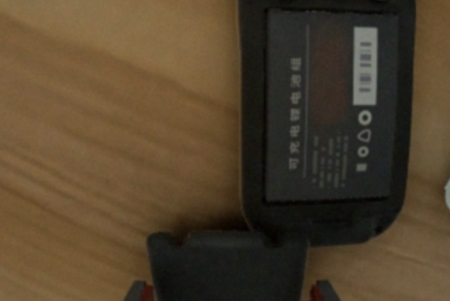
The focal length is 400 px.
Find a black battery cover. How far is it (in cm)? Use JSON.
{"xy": [218, 296], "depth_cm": 15.5}
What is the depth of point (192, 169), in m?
0.17
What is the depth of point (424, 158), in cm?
17.1
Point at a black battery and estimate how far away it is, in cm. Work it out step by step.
Position in the image: (314, 64)
Edges: (330, 198), (332, 12)
Apparent size = sqrt((332 - 330)^2 + (198 - 12)^2) = 186 px
Physical size ≈ 7.3 cm
Depth = focal length * physical size / apparent size = 400 * 7.3 / 186 = 15.7 cm
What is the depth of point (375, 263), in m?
0.18
